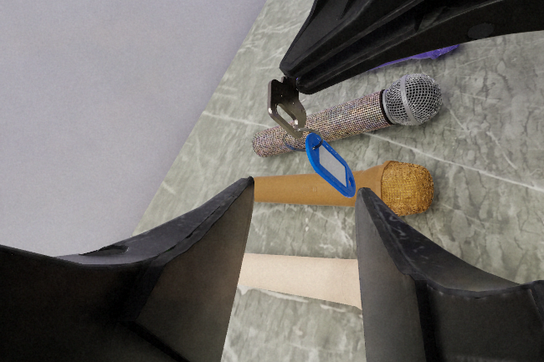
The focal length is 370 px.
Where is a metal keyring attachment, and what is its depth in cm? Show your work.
Position in the image: (281, 91)
Edge pixels: (277, 80), (294, 138)
Size in the image = √((294 - 277)² + (138 - 80)²) = 60 px
True size ≈ 2.7 cm
Distance from the camera = focal length · true size / size in the image = 370 · 2.7 / 60 = 16.7 cm
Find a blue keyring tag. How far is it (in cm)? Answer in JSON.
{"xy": [325, 156], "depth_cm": 18.2}
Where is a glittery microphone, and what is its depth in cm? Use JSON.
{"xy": [403, 106], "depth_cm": 35.1}
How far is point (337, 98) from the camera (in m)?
0.48
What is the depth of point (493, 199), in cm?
29.3
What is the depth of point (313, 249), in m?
0.36
